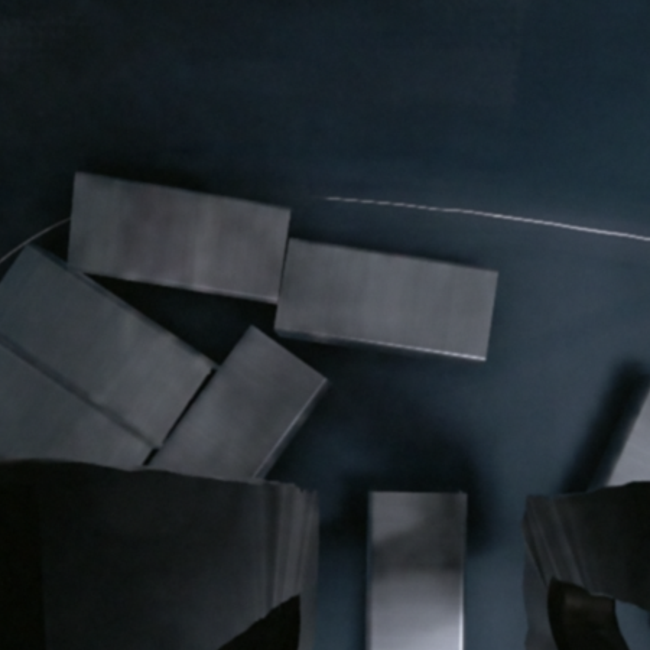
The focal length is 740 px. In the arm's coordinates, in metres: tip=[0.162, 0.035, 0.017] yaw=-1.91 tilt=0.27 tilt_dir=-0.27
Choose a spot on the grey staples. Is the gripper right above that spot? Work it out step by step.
Grey staples: pixel (143, 241)
Going straight down, the gripper lands at: (412, 548)
Offset right in the image ~ -0.035 m
Offset up in the image ~ 0.040 m
Image right, in the arm's axes = (cos(yaw), sin(yaw)) = (cos(-1.91), sin(-1.91)) = (-0.333, -0.943)
Image up, in the arm's axes = (-sin(yaw), cos(yaw)) = (0.943, -0.333)
Move = offset right * image right + offset up * image up = -0.035 * (-0.333, -0.943) + 0.040 * (0.943, -0.333) = (0.049, 0.020) m
Goal = tip + move = (0.162, 0.035) + (0.049, 0.020) = (0.211, 0.055) m
Length of the move = sqrt(0.049**2 + 0.020**2) = 0.053 m
Lined up (within 0.02 m)? 0.053 >= 0.02, so no
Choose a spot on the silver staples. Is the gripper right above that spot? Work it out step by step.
Silver staples: pixel (438, 295)
Going straight down, the gripper lands at: (412, 548)
Offset right in the image ~ 0.003 m
Offset up in the image ~ 0.033 m
Image right, in the arm's axes = (cos(yaw), sin(yaw)) = (cos(-1.91), sin(-1.91)) = (-0.333, -0.943)
Image up, in the arm's axes = (-sin(yaw), cos(yaw)) = (0.943, -0.333)
Move = offset right * image right + offset up * image up = 0.003 * (-0.333, -0.943) + 0.033 * (0.943, -0.333) = (0.030, -0.014) m
Goal = tip + move = (0.162, 0.035) + (0.030, -0.014) = (0.192, 0.021) m
Length of the move = sqrt(0.030**2 + (-0.014)**2) = 0.033 m
Lined up (within 0.02 m)? 0.033 >= 0.02, so no
